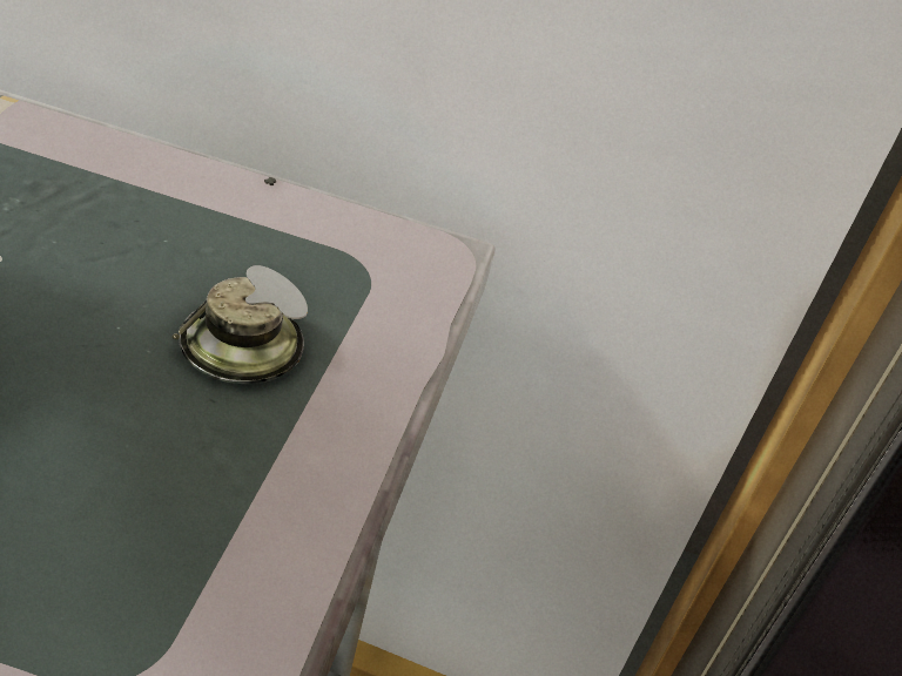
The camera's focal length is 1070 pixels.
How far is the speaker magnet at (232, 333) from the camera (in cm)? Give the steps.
Physical size ≈ 5.6 cm
Edge pixels: (200, 305), (280, 376)
Apparent size = sqrt((280 - 200)^2 + (376 - 305)^2) = 107 px
Distance from the camera = focal length * physical size / apparent size = 1070 * 5.6 / 107 = 56.0 cm
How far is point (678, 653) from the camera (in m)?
0.88
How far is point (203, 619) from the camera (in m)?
0.43
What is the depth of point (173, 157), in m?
0.68
